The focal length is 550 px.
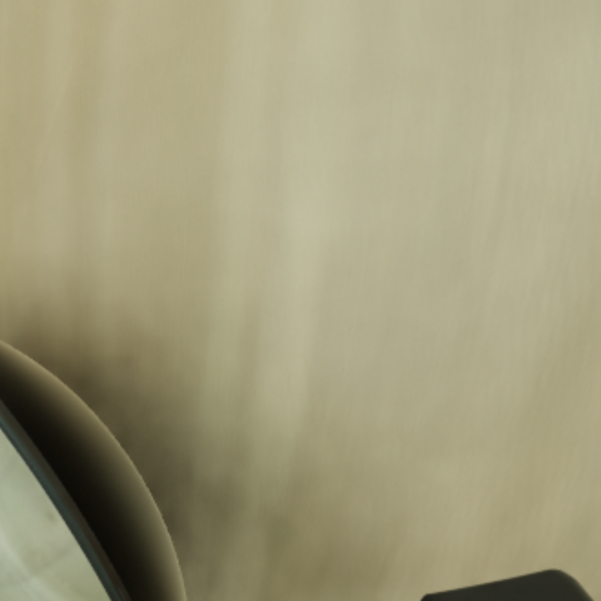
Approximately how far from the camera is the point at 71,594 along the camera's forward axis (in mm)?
194

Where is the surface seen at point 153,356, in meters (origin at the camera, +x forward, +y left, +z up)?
(0.160, 0.044, -0.016)

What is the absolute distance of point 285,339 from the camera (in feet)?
0.455

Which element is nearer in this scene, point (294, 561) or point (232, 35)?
point (232, 35)

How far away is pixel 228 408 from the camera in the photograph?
151 millimetres

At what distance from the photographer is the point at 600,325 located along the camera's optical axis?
0.340ft

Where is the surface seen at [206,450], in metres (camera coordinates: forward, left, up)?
(0.158, 0.028, -0.045)

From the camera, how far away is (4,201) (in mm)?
178

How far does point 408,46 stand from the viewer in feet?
0.359

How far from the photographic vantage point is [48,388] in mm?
127

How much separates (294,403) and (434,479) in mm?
41

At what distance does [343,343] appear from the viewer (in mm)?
132

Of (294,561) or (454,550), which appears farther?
(294,561)

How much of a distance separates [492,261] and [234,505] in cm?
10.5

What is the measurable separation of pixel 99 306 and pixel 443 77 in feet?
0.400

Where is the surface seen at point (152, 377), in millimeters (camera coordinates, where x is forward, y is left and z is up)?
(162, 46, -24)

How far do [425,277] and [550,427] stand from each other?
4.3 centimetres

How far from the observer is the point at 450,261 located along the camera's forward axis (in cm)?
11.6

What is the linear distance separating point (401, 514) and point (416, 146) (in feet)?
0.293

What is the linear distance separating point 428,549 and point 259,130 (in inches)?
4.48
